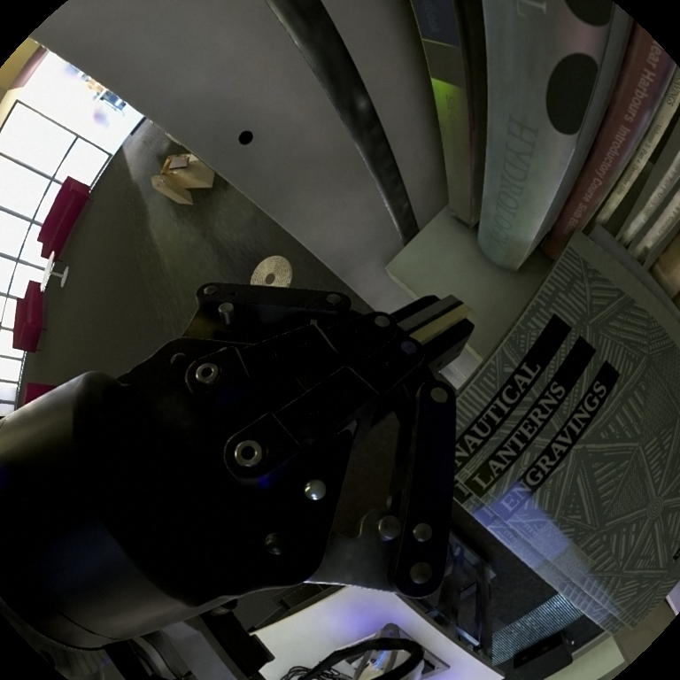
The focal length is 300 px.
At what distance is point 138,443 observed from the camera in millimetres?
62

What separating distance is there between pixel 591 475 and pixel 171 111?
0.844ft

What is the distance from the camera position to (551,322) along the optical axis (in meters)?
0.14

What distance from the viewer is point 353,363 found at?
0.10 m

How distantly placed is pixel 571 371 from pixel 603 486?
7.3 centimetres

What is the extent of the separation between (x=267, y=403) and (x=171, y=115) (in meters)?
0.10

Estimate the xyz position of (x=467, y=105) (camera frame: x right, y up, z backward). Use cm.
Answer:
(6.0, 11.0, -10.2)

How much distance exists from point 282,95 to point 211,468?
0.14 meters

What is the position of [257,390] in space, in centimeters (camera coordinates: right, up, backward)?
(-2.2, -1.4, -7.9)

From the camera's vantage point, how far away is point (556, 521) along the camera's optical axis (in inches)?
4.54

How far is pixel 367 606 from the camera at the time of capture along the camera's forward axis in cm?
58.2

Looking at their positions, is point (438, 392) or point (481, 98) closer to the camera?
point (438, 392)

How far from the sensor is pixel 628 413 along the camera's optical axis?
11.1 cm

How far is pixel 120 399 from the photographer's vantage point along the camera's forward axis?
0.07 metres

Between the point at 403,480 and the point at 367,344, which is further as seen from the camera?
the point at 367,344

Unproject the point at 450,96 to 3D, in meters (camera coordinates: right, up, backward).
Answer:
(0.053, 0.117, -0.104)

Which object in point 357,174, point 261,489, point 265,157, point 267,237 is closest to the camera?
point 261,489

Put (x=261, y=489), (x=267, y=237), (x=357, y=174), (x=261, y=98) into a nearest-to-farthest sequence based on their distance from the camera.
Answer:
(x=261, y=489) < (x=261, y=98) < (x=357, y=174) < (x=267, y=237)

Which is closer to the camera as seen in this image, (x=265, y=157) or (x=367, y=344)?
(x=367, y=344)

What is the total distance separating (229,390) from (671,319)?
242 mm

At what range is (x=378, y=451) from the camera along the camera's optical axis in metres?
1.39

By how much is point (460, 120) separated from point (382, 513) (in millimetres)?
169

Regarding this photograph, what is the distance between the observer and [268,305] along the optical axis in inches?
4.03
